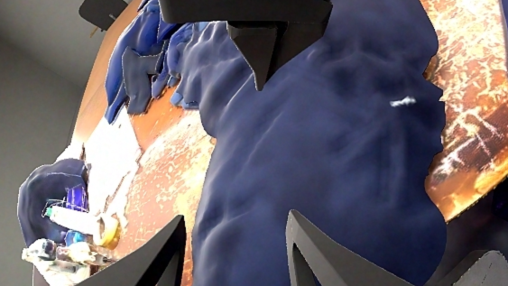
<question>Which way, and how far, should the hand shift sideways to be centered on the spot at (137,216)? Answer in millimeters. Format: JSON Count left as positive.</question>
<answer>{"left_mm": 197}</answer>
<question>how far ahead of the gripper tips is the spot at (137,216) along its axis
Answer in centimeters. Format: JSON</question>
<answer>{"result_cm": 28.7}</answer>
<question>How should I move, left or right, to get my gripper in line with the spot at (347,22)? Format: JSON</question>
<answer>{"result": "right"}</answer>
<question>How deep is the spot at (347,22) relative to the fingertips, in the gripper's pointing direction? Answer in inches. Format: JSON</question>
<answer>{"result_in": 8.3}</answer>
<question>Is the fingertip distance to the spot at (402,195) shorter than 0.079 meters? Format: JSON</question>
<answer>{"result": false}</answer>
